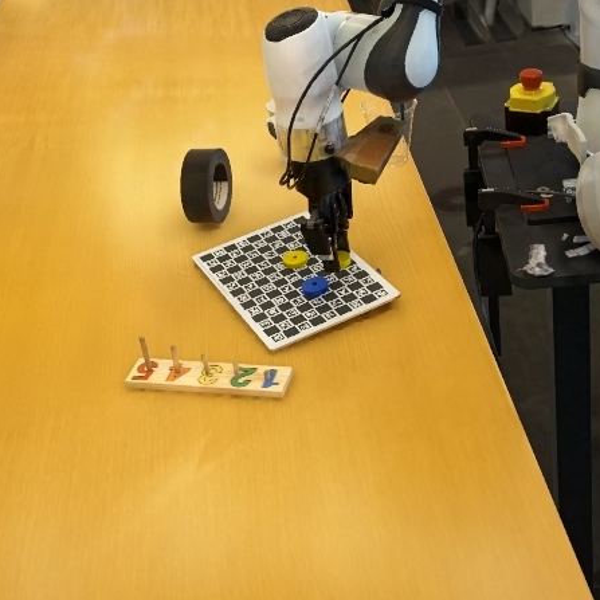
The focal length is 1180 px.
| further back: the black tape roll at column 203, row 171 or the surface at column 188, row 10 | The surface at column 188, row 10. |
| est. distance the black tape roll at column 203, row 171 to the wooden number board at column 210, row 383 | 0.4 m. |
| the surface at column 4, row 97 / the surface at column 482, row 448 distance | 1.6 m. |
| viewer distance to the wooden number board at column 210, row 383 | 1.5 m. |
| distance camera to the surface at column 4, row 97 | 2.5 m. |
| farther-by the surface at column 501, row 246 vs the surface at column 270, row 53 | 0.4 m. |
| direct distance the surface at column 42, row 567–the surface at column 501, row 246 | 0.9 m. |
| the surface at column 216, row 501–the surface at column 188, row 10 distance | 1.8 m. |
